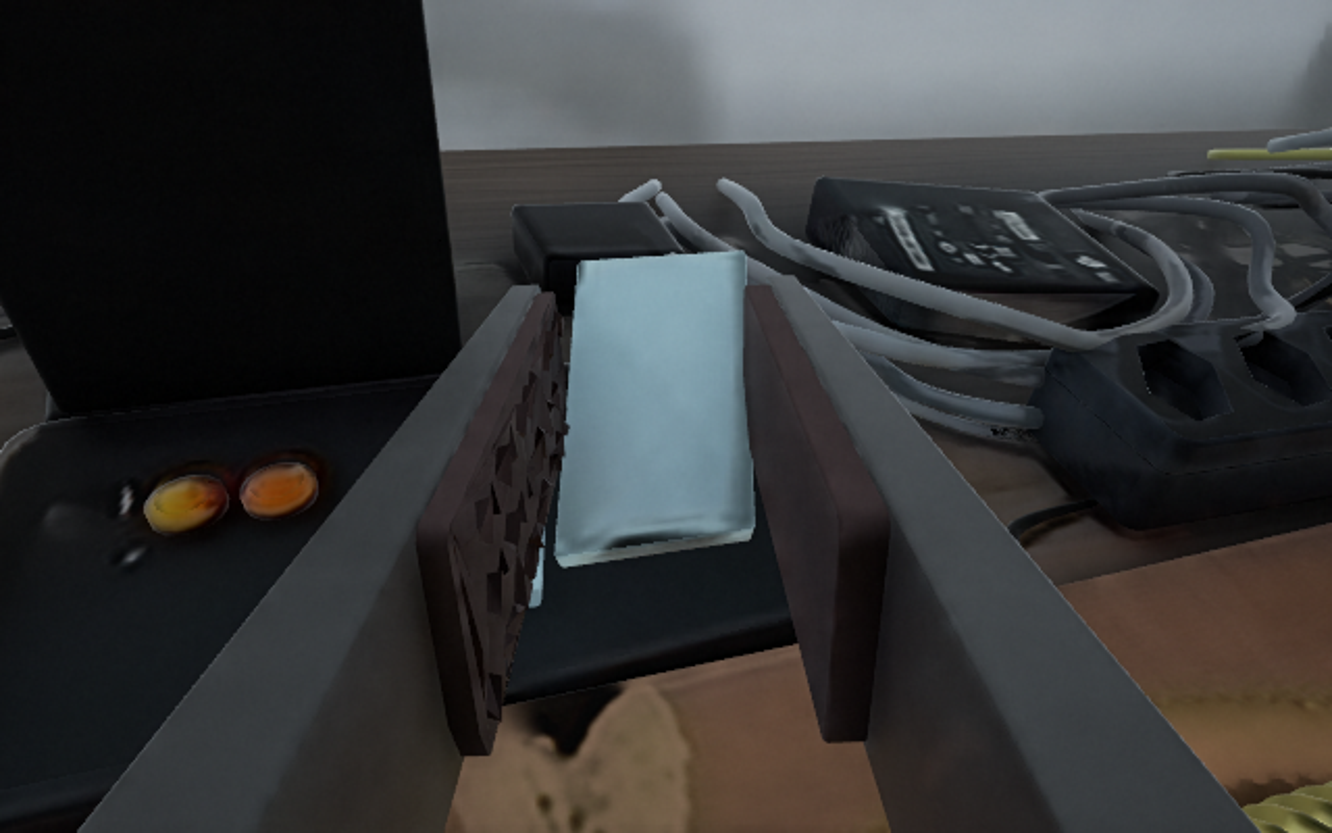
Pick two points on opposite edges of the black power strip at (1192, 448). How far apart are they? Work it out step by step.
True span ≈ 5.4 cm
Edges: (1172, 325), (1204, 520)
Apparent span = √((1204 − 1172)² + (520 − 325)²) = 198 px
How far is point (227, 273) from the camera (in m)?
0.164
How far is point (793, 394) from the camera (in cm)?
6.2
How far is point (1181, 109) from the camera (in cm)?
51.1
